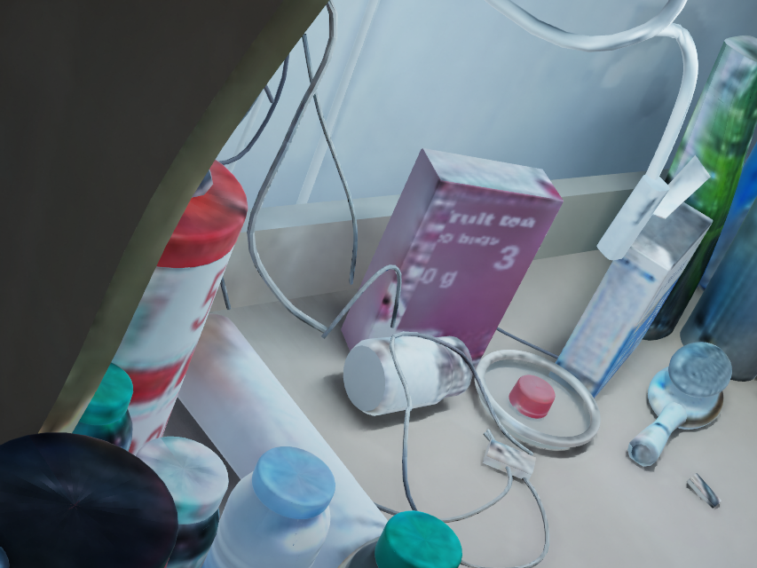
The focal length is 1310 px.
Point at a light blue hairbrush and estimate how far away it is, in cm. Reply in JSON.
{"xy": [704, 371], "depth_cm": 102.7}
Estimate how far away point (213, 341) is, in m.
0.80
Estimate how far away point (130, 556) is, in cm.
55.8
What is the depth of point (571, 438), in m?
0.93
